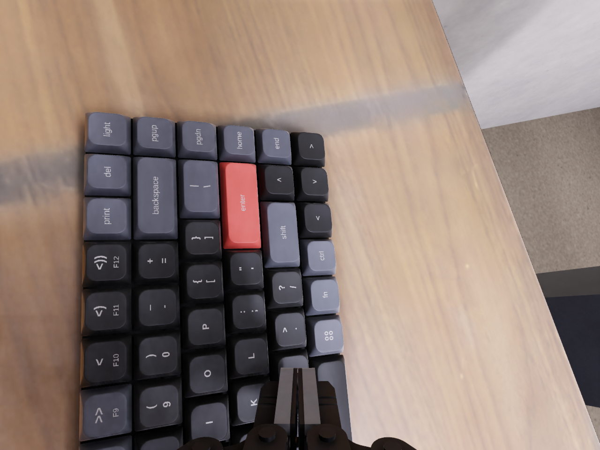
the spot at (35, 175) L/R of the fingertips = Left.
hand lateral shift for the spot at (415, 101) = Right by 7.6 cm.
end effector advance needed to reach the spot at (299, 214) = 6.1 cm.
the spot at (299, 214) up/down from approach axis (gripper frame) = Up by 6.2 cm.
end effector advance needed to reach the spot at (415, 101) = 13.8 cm.
